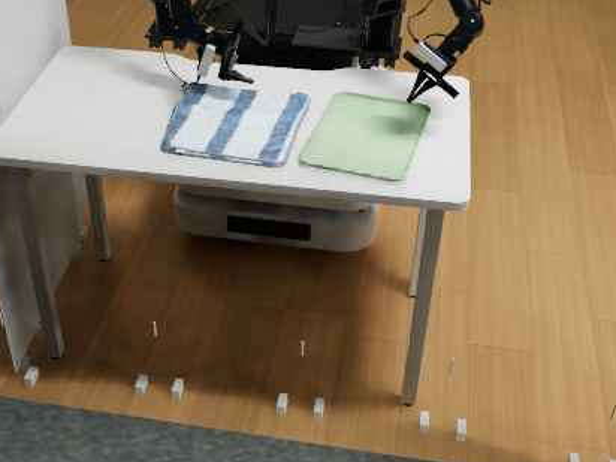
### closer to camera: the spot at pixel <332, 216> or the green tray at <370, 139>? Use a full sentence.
Out of the spot at pixel <332, 216> and the green tray at <370, 139>, closest to the camera is the green tray at <370, 139>.

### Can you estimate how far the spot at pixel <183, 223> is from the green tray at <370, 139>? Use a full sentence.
The real-world distance between the green tray at <370, 139> and the spot at pixel <183, 223> is approximately 0.98 m.

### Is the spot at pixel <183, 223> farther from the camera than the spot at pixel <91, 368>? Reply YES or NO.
YES.

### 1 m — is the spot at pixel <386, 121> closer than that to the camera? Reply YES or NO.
NO.

